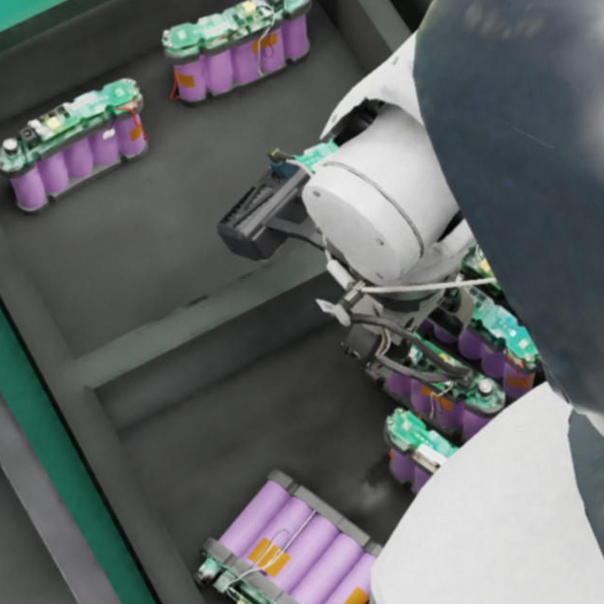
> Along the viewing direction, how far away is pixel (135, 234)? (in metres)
1.60 m
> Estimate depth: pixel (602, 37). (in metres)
0.61 m
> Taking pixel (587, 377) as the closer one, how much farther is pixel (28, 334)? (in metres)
0.77 m
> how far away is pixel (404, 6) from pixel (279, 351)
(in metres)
0.30 m
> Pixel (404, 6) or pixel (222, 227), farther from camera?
Pixel (404, 6)
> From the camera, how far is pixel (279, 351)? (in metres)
1.55 m
